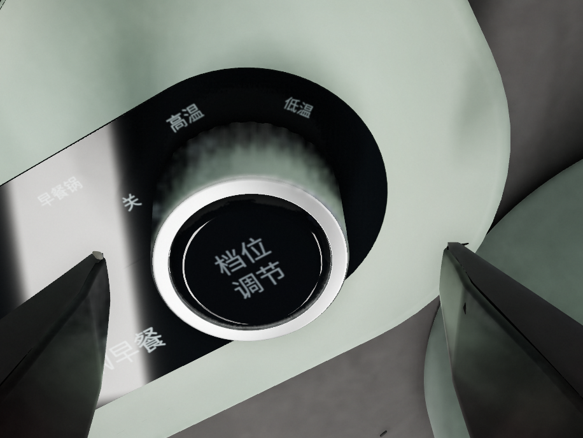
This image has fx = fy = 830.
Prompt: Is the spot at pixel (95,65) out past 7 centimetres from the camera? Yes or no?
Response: Yes

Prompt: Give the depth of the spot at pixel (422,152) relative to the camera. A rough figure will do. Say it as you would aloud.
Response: Fifteen centimetres

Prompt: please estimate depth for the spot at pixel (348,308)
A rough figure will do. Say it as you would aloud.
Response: Sixteen centimetres

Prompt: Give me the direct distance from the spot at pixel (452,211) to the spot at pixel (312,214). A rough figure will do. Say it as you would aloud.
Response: Four centimetres

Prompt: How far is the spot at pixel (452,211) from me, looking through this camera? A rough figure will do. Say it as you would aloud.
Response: Fifteen centimetres

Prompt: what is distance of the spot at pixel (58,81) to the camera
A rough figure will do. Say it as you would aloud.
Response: Fourteen centimetres

